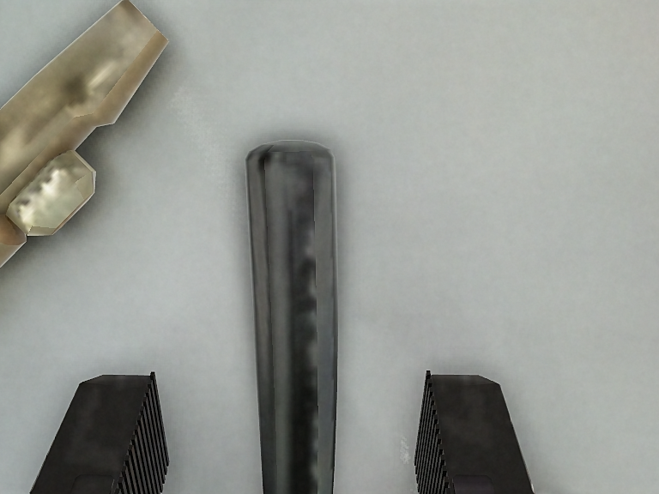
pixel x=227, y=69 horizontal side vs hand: Left.
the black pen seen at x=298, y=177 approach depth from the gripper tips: 2.3 centimetres.
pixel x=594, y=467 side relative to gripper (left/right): Right.
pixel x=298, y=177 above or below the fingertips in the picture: Above.
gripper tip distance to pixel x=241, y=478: 2.4 centimetres.
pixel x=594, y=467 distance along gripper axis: 0.8 centimetres.
